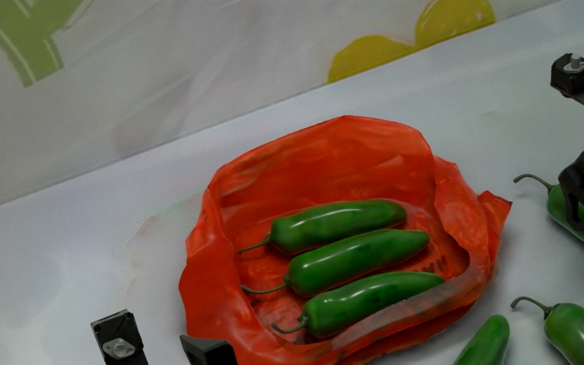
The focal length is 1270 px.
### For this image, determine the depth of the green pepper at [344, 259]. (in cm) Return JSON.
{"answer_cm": 111.7}

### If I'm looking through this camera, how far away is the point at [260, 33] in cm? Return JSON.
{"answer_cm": 126.3}

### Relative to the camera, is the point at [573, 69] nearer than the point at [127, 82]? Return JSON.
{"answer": true}

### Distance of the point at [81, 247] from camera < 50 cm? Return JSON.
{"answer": false}

